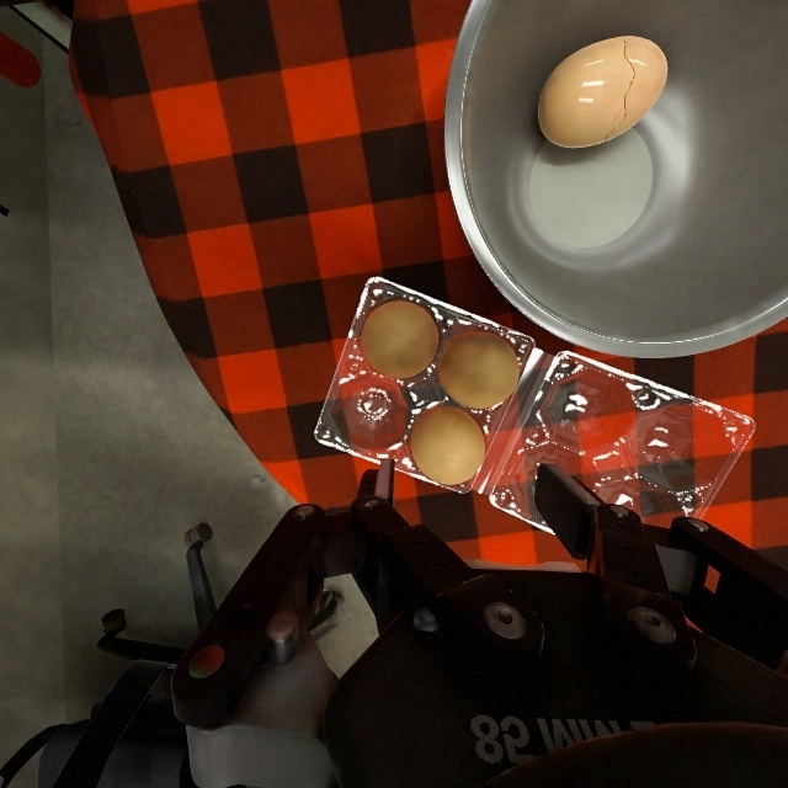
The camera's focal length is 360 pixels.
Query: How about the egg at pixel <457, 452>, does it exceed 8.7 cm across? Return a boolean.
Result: False
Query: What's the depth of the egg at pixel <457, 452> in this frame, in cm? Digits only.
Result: 18.6
